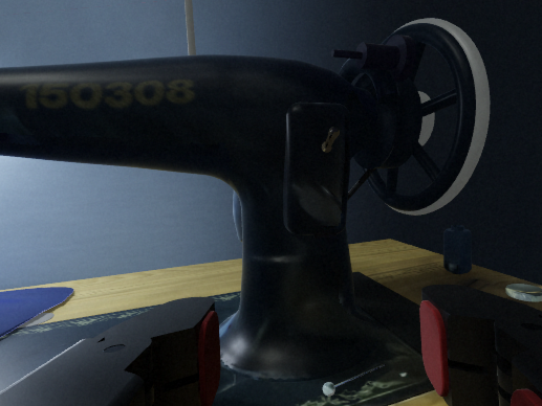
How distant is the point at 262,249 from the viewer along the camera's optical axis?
0.646ft

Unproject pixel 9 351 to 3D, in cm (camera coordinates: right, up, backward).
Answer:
(-16.5, -9.8, -24.2)

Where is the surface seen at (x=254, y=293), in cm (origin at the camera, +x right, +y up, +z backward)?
(-0.5, -5.5, -20.1)

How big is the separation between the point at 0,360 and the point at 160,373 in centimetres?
17.1

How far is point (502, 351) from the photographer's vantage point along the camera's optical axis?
0.305ft

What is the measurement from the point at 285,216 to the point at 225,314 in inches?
4.72

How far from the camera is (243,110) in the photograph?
17.5cm

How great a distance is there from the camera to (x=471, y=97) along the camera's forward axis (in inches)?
6.71

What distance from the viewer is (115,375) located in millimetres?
92

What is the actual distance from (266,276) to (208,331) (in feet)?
0.206

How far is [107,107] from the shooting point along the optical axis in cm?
17.0

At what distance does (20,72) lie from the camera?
171 millimetres

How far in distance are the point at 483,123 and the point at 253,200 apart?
141 mm

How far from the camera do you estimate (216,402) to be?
164 millimetres
